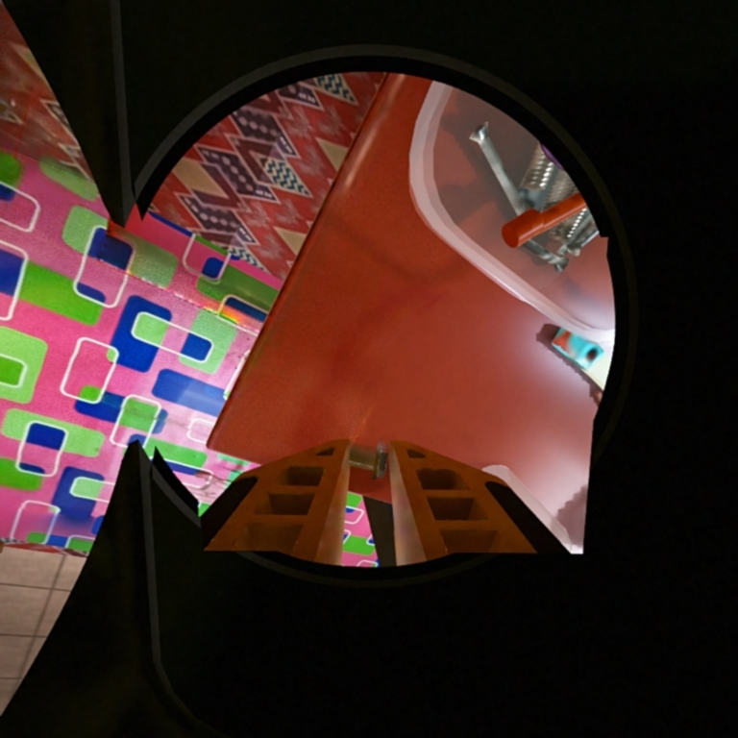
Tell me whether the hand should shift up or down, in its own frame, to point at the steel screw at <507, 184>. up
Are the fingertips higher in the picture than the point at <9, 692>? yes
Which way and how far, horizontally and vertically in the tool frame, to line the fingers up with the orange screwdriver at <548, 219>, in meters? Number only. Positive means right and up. [0.068, 0.069]
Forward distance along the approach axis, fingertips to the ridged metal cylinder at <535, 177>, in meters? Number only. 0.061
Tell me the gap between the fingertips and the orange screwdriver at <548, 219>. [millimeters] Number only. 110
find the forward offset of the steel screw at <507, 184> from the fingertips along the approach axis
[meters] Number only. 0.065
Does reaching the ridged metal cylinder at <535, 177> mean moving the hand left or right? right
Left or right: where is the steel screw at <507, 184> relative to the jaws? right
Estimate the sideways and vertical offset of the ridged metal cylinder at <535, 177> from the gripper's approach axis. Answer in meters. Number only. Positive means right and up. [0.064, 0.083]
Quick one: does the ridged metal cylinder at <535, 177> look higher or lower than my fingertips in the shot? higher
